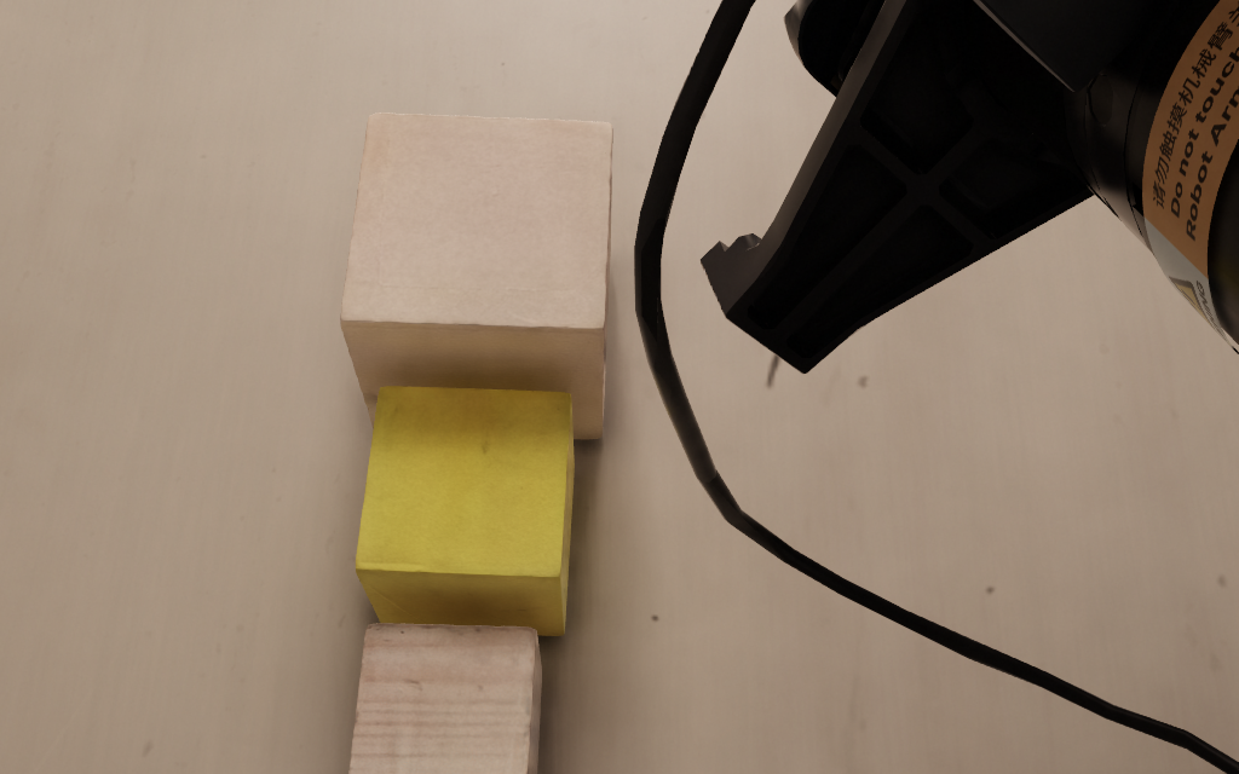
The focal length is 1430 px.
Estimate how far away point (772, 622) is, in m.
0.472
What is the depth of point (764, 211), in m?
0.545
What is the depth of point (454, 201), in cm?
45.0
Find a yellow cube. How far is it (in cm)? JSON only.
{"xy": [437, 495], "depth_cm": 42.6}
